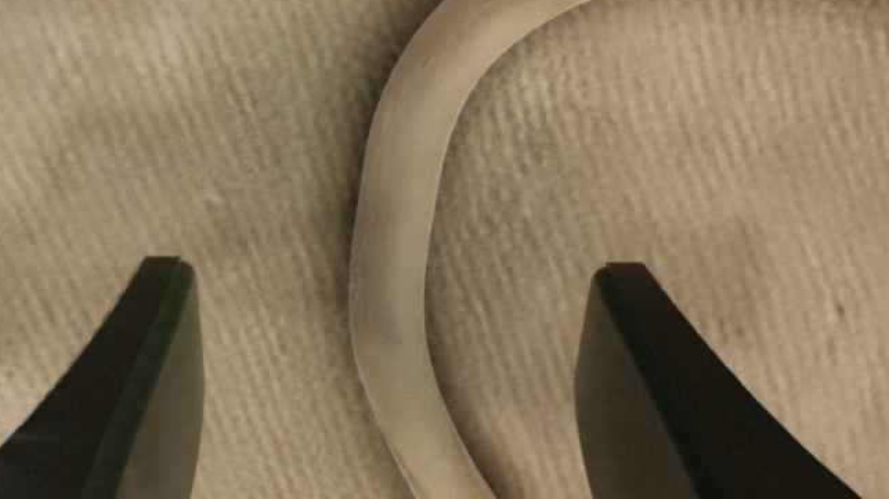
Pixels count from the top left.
Q1. Fingertips to the surface at [844, 4], what's the distance? Reply in plain English.
A1. The surface at [844, 4] is 0.107 m away.

Q2. Fingertips to the surface at [411, 61], what's the distance? Reply in plain English.
A2. The surface at [411, 61] is 0.057 m away.

